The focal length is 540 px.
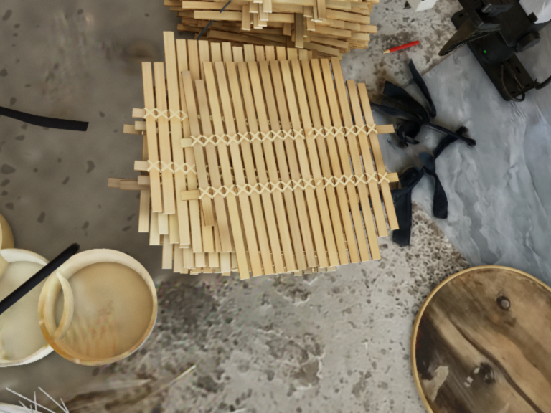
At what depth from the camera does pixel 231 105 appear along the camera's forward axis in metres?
0.800

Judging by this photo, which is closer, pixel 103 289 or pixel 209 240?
pixel 209 240

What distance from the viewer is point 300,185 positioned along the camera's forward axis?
2.553ft

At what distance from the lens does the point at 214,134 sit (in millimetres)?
775

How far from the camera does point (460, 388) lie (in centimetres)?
85.8

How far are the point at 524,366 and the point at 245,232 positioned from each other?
1.696 ft

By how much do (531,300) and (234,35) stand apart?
0.670m

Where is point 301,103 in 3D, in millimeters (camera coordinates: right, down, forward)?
(39, -156, 821)

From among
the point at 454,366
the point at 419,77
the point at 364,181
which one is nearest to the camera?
the point at 364,181

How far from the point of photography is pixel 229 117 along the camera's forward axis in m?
0.786

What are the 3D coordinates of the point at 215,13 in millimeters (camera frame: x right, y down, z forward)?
(-93, -300, 840)

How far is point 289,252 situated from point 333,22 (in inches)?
15.43

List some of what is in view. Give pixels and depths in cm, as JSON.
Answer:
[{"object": "tan bamboo slat mat", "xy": [359, 180], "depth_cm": 80.2}, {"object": "black cloth ties", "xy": [412, 176], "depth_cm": 94.6}, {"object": "small round bamboo basket", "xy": [117, 322], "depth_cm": 80.8}]

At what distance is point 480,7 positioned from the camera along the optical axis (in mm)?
657

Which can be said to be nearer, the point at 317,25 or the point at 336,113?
the point at 336,113

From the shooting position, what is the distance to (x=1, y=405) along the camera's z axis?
737mm

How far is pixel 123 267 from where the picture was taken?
831 mm

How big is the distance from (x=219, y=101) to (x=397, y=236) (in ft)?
1.228
